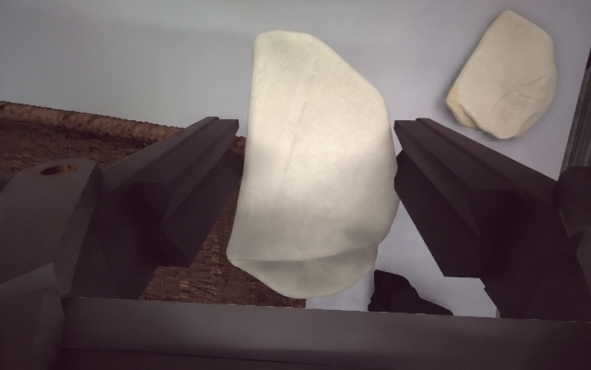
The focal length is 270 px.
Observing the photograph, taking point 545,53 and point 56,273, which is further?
point 545,53

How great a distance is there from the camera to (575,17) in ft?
0.73

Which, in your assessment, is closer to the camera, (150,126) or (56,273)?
(56,273)

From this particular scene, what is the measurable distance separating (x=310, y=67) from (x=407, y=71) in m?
0.18

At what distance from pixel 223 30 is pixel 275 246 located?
227 millimetres

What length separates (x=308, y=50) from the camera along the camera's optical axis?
0.309 feet

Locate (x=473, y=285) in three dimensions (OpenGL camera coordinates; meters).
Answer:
(0.174, -0.098, -0.265)

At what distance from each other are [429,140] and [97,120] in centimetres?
16.6

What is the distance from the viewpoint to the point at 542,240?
0.141 ft

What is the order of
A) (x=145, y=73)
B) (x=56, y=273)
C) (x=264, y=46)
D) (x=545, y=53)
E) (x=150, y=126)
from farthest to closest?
(x=145, y=73) → (x=545, y=53) → (x=150, y=126) → (x=264, y=46) → (x=56, y=273)

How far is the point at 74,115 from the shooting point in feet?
0.50

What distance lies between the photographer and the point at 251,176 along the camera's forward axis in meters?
0.10

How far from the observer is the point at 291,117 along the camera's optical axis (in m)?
0.10

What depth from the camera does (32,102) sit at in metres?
0.27

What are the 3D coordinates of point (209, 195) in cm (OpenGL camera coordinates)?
(-2.5, -0.3, -7.8)

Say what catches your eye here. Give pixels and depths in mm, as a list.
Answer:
- cream sock [323,201]: 96 mm

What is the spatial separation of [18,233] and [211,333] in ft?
0.08

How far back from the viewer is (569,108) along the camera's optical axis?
23.5 centimetres
